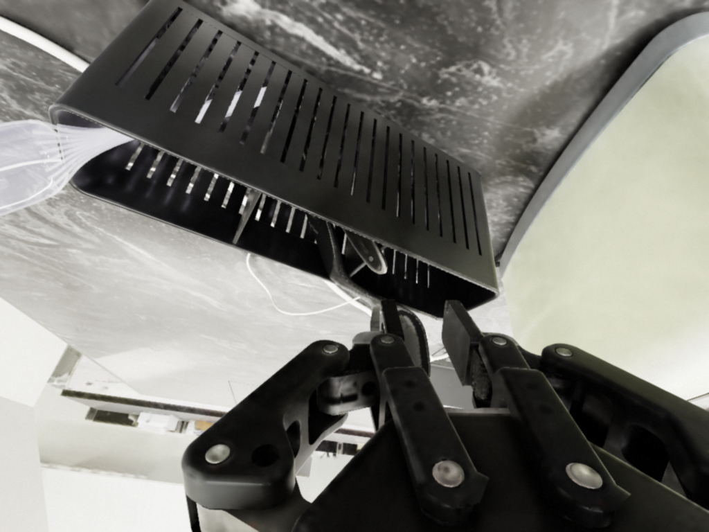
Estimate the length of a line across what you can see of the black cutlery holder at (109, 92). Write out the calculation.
True size ~ 25.9 cm
Edge pixels: (85, 69), (487, 302)
Size in the image = sqrt((487 - 85)**2 + (302 - 69)**2) = 465 px
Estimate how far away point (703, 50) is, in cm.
17.0
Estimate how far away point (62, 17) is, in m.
0.223
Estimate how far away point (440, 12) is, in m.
0.200
